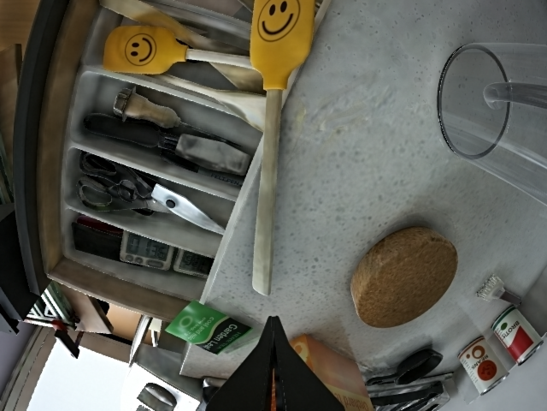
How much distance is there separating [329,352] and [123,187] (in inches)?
13.90

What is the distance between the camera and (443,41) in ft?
0.485

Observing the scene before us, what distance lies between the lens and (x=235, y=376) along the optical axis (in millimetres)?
90

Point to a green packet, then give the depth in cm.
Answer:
(200, 324), 23.9 cm

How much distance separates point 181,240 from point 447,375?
2.143 feet

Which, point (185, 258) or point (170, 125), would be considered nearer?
point (170, 125)

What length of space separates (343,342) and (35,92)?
1.484ft

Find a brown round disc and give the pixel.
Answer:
[418, 274]

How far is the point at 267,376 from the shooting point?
0.092m

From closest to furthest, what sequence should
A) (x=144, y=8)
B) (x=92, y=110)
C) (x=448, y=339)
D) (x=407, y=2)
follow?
1. (x=407, y=2)
2. (x=144, y=8)
3. (x=92, y=110)
4. (x=448, y=339)

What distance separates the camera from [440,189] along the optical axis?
8.14 inches

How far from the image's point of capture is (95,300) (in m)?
0.448

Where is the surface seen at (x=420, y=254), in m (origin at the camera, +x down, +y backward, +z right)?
(0.042, -0.197, 0.124)

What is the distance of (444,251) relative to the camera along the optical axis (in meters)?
0.200

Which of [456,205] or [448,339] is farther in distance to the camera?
[448,339]

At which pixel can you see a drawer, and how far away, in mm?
[69,23], 162 mm

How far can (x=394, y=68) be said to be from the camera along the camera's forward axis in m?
0.157

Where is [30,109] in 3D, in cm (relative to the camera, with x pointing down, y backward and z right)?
(-9.8, -17.3, -24.8)

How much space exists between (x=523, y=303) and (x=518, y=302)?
4.6cm

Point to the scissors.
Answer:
(122,199)

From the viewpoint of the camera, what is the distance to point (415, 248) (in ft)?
0.633
